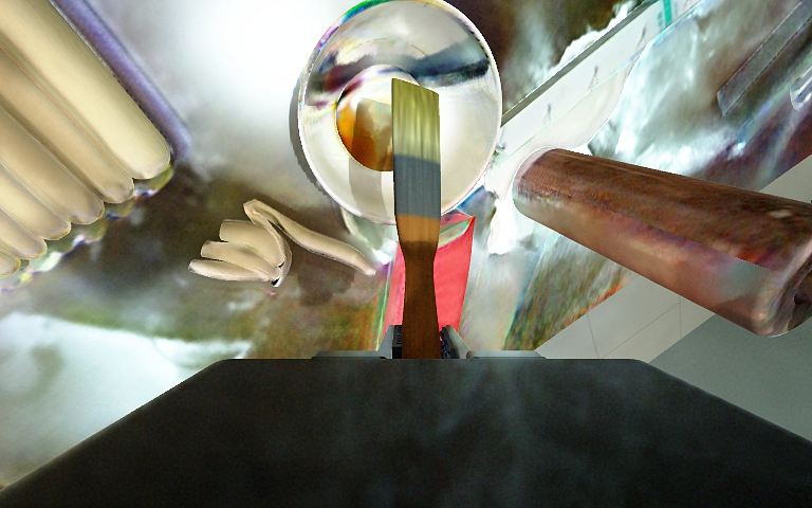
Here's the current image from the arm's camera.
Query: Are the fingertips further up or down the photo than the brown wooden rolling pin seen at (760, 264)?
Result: Down.
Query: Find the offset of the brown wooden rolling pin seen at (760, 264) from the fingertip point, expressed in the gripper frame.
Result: 0.19 meters right; 0.04 meters up; 0.01 meters forward.
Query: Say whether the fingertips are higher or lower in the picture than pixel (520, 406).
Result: Higher.
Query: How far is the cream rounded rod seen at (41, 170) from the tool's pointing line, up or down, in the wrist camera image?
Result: 0.10 meters up.
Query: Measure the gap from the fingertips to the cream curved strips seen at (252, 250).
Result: About 0.19 meters.
